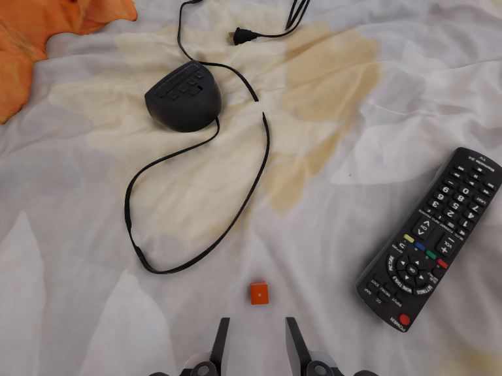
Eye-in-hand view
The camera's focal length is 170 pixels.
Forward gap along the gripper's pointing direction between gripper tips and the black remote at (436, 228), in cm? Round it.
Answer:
3
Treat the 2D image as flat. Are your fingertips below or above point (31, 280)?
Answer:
below
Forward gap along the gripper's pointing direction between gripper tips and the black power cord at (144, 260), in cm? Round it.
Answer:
5
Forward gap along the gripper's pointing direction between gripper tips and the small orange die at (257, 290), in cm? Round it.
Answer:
3
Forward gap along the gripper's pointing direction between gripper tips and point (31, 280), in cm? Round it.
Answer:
5
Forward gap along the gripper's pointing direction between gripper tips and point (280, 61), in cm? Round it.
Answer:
11
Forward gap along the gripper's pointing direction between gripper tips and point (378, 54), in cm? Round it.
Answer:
11
